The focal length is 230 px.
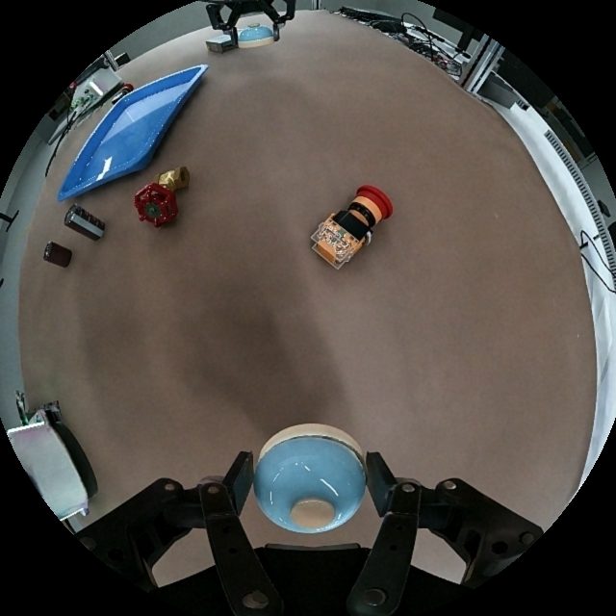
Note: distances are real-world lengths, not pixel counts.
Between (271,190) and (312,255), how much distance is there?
3.40 inches

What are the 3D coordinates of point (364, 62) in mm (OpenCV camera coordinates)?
(124, -541, 269)

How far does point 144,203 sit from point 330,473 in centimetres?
26.2

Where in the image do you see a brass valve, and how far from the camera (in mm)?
[164, 183], 184 mm

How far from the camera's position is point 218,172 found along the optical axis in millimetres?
215

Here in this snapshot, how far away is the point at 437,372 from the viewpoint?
7.32 inches

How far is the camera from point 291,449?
92 mm

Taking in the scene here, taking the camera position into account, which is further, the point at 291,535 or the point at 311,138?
the point at 311,138

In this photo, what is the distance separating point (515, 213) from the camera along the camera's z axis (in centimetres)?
21.5

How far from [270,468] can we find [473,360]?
0.216 metres

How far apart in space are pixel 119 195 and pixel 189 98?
0.775ft

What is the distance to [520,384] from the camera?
182 millimetres

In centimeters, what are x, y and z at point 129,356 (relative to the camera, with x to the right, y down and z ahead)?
(-19.3, 5.2, 18.6)

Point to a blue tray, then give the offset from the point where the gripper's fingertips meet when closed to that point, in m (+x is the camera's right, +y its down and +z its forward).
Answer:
(109, 159), offset (-0.358, -0.362, 0.111)

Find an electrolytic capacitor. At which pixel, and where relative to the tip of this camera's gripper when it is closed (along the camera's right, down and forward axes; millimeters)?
[94,228], offset (-282, -200, 74)

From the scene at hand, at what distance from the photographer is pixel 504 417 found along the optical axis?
0.580ft

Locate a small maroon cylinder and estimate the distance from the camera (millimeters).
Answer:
(63,260), 186 millimeters

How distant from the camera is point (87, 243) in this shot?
20.5 centimetres

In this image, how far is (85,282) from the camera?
0.197 metres

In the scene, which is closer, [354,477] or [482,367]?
[354,477]

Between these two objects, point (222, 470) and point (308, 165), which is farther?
point (308, 165)
